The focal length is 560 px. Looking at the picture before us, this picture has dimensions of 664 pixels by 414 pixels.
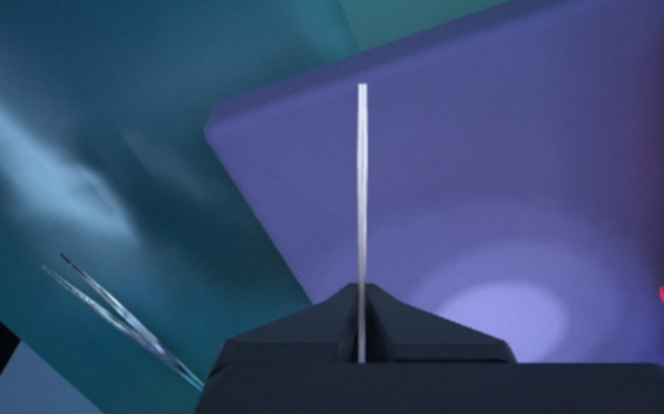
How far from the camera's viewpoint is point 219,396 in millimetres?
79

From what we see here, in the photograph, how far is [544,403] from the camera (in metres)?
0.076

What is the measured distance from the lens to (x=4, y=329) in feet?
2.057

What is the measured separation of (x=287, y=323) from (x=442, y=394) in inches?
1.35

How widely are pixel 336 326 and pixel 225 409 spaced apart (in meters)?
0.028

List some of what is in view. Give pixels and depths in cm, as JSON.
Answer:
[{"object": "thin straight rod", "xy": [360, 167], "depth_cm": 13.7}]

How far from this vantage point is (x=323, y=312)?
0.114m

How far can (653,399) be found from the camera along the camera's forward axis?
0.243ft

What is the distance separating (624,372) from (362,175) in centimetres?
7.5

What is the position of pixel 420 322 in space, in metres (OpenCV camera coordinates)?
(0.017, 0.021, 0.104)

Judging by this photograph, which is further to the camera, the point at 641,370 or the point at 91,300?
the point at 91,300

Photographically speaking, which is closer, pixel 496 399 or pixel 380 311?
pixel 496 399

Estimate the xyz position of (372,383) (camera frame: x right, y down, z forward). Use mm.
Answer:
(6, 25, 80)

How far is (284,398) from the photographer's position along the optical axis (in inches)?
3.12

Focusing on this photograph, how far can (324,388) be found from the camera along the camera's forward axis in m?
0.080

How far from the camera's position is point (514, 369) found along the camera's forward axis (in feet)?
0.266
